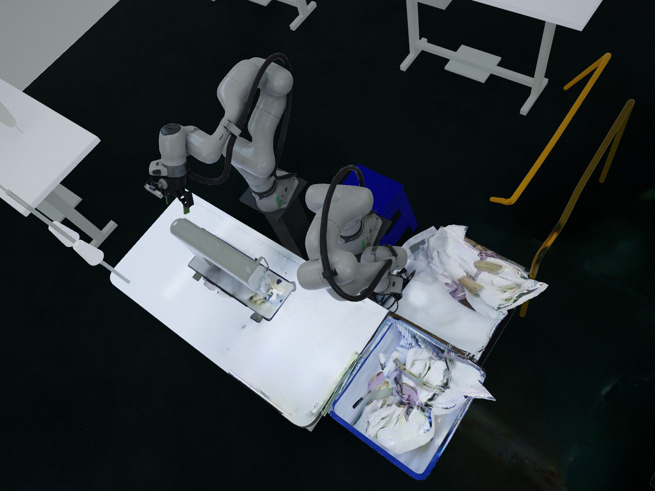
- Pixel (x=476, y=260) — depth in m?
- 2.28 m
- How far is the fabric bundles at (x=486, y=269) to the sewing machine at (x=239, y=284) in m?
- 1.07 m
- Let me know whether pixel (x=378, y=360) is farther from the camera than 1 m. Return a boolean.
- True
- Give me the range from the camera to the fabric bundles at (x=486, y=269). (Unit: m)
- 2.23 m
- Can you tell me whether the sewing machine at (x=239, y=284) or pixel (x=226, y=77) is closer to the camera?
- Pixel (x=226, y=77)
